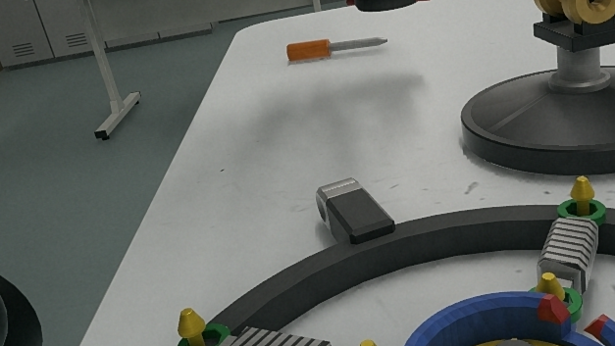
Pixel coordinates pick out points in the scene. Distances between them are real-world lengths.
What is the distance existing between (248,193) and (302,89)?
18.5cm

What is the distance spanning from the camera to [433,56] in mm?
549

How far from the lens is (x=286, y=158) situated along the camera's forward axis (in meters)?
0.40

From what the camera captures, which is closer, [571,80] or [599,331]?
[599,331]

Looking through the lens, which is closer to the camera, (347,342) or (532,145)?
(347,342)

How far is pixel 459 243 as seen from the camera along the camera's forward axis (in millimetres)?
264

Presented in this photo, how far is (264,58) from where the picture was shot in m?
0.66

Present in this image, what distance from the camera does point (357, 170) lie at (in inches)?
14.44

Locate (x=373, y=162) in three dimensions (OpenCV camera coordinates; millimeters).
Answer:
(38, -6, 372)

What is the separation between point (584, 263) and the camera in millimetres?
210

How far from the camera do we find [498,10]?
0.66 metres

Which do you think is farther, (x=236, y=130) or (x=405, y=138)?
(x=236, y=130)

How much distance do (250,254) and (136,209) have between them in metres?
2.04

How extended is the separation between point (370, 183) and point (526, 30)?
0.30 m

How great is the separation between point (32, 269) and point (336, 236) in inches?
76.07

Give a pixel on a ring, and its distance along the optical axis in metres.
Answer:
(393, 246), 0.262 metres

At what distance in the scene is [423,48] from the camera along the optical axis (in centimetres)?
57.9

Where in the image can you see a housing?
(533, 320)

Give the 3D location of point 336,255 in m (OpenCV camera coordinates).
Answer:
(0.012, 0.033, 0.260)
